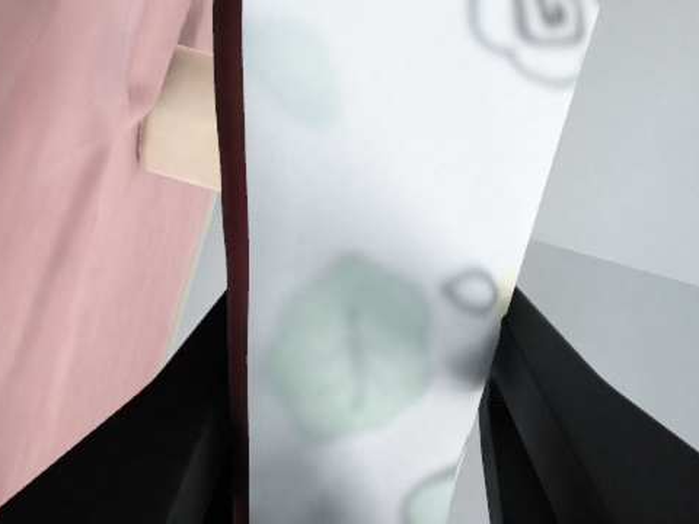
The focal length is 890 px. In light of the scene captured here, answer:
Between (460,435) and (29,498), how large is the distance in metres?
0.050

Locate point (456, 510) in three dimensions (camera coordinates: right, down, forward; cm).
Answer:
(11.7, 27.0, 96.3)

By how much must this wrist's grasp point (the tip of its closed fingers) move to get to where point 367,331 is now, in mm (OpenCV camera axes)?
(-1, 1, -37)

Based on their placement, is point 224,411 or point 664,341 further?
point 664,341

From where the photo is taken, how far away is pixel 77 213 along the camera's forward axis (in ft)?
1.086

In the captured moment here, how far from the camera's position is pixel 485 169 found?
3.88 inches

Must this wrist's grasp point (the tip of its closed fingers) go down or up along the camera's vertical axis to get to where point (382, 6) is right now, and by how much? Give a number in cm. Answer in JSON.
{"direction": "up", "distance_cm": 3.1}

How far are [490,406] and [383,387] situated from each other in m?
0.028

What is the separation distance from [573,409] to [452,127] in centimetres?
3.2

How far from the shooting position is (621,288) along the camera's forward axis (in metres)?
1.191

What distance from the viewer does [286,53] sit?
0.081 meters

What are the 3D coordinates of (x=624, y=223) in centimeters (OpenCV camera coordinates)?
(35.6, -5.0, 114.6)

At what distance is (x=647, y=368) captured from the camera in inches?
44.44

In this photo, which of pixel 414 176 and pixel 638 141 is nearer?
pixel 414 176

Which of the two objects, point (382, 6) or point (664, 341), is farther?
point (664, 341)

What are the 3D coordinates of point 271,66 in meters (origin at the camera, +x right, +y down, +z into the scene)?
(-0.007, -0.018, 0.080)

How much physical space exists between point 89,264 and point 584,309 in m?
0.866

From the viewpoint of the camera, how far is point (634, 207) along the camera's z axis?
1.118m

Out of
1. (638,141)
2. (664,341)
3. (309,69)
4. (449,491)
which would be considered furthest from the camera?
(664,341)

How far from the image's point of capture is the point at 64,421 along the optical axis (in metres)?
0.440

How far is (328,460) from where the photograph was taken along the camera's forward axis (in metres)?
0.092

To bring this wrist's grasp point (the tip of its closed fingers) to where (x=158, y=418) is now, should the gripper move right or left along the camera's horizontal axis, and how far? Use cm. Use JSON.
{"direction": "left", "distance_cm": 2.1}

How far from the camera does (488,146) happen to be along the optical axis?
0.322ft

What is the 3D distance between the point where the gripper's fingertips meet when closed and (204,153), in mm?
327

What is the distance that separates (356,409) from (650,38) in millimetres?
906

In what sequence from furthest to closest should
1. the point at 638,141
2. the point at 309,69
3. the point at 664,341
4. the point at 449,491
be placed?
the point at 664,341
the point at 638,141
the point at 449,491
the point at 309,69
